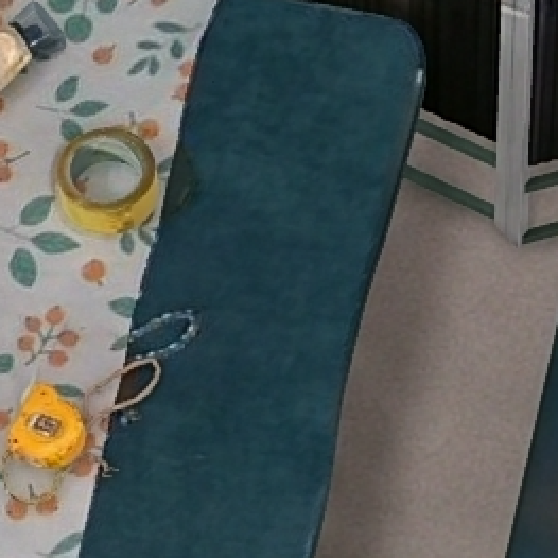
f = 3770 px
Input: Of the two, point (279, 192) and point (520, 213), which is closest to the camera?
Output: point (279, 192)
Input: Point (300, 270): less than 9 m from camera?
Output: yes
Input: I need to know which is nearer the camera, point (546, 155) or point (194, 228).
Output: point (194, 228)
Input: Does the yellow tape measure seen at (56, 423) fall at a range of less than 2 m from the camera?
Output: no
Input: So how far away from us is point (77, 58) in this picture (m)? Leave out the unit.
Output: 3.92
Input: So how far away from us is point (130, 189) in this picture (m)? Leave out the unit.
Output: 3.84
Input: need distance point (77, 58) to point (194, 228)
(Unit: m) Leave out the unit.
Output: 0.24
